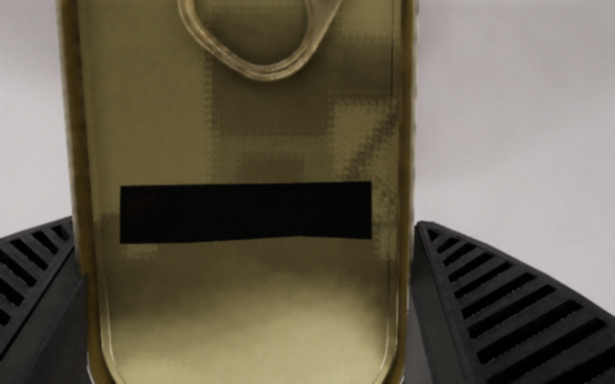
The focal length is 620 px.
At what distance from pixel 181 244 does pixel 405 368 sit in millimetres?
43

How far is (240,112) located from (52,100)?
11.2 centimetres

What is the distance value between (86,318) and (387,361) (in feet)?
0.171

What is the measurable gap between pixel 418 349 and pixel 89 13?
0.238 feet

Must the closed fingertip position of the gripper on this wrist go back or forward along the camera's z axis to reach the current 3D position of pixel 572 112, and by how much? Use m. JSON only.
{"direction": "forward", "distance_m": 0.062}

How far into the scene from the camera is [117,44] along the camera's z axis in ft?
0.322

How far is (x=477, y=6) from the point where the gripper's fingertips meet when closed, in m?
0.108

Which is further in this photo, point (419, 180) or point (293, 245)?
point (419, 180)

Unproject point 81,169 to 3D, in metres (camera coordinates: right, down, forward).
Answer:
(-0.037, -0.004, 0.100)

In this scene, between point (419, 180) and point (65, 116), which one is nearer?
point (65, 116)

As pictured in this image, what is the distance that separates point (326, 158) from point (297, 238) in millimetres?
14

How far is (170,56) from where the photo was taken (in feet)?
0.323

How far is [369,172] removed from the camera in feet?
0.335

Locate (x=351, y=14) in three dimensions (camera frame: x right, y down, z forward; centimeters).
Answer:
(0.7, -2.8, 9.7)

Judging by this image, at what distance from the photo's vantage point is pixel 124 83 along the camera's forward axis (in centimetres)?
9.9

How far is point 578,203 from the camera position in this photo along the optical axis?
195mm

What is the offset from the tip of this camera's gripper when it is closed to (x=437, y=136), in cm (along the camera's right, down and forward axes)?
(5.1, -3.2, 6.3)

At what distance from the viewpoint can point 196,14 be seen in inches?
3.78

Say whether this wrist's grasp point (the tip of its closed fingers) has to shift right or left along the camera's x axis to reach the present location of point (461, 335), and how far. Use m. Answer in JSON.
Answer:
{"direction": "right", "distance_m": 0.033}

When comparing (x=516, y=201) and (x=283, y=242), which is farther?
(x=516, y=201)

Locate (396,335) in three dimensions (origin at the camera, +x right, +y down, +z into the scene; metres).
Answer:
(0.016, 0.025, 0.108)

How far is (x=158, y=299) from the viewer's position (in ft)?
0.347

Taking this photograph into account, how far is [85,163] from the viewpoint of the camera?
101 millimetres

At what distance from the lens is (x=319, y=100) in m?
0.100
